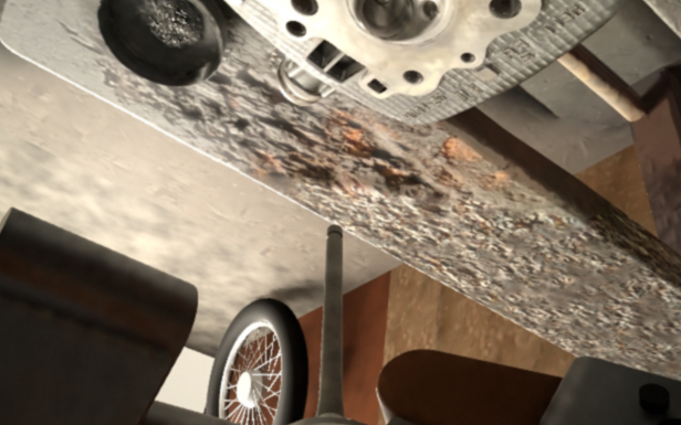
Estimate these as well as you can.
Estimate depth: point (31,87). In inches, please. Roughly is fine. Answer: Roughly 52 inches.
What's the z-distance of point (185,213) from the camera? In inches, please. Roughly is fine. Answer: The camera is 66 inches from point (185,213).
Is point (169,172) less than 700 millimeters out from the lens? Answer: No
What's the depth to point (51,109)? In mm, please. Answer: About 1379 millimeters from the camera.
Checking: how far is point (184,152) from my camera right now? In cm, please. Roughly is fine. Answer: Looks like 145 centimeters.
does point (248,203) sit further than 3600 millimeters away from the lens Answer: No
